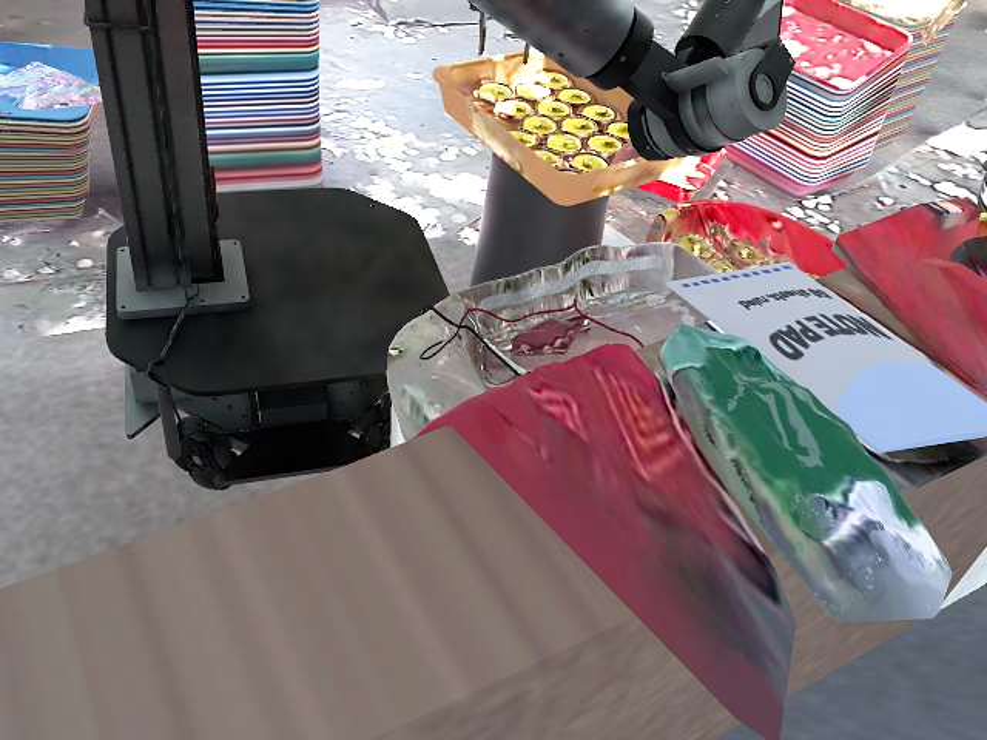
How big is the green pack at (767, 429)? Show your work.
Real span ~ 28.6 cm
Endpoints: (685, 324), (916, 619)
Apparent span = sqrt((916 - 685)**2 + (619 - 324)**2) = 375 px
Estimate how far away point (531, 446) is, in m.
0.64
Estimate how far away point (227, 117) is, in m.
1.92
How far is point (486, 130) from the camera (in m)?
1.55
